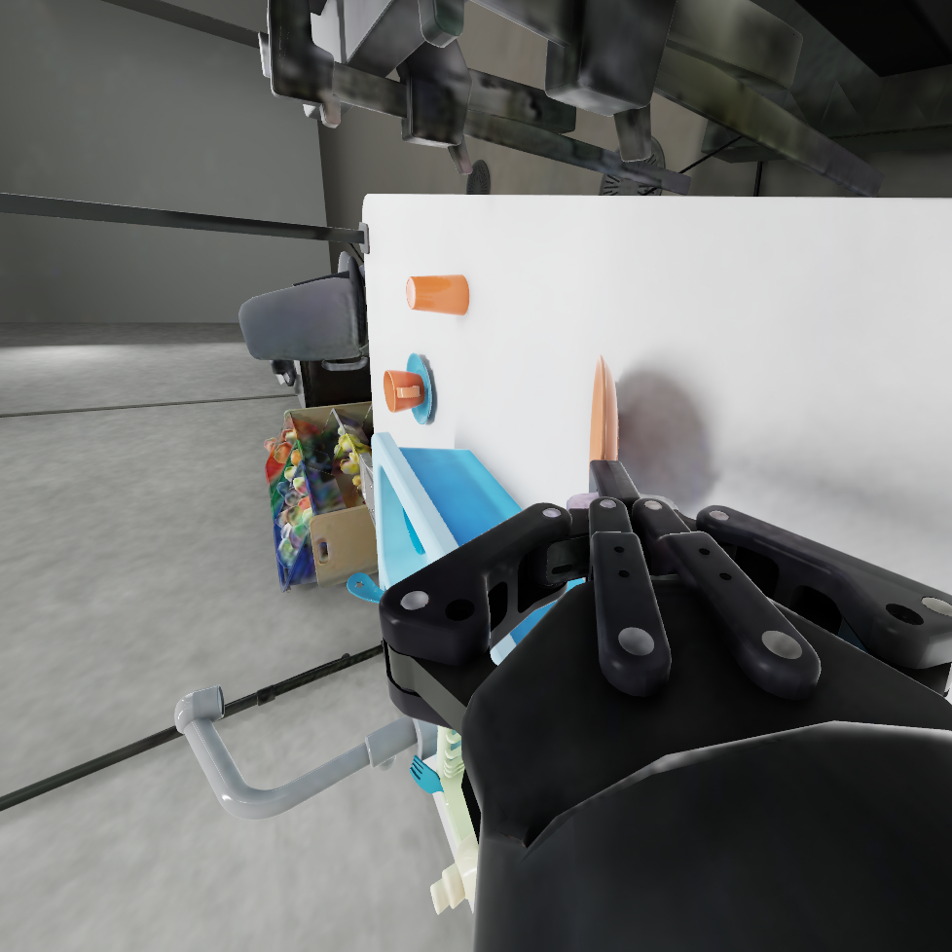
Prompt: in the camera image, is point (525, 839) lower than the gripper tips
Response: Yes

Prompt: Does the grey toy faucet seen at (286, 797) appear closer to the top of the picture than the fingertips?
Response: No

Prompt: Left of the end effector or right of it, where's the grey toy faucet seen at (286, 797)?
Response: Left

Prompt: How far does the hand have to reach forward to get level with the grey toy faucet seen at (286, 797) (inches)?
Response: About 2.2in

